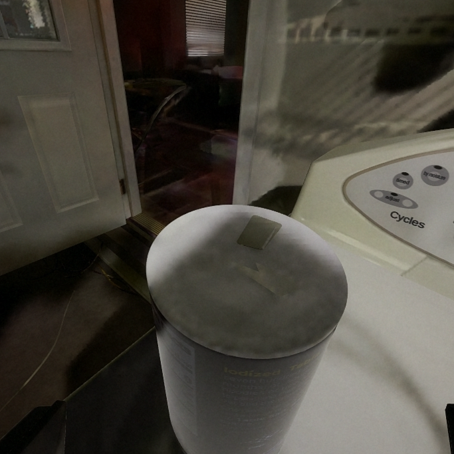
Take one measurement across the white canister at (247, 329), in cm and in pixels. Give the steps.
Real span ≈ 6.5 cm
Opposite edges: (155, 329), (335, 329)
Apparent span = 335 - 155 = 180 px
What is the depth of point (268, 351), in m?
0.077
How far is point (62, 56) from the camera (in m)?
1.025
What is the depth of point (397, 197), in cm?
29.0
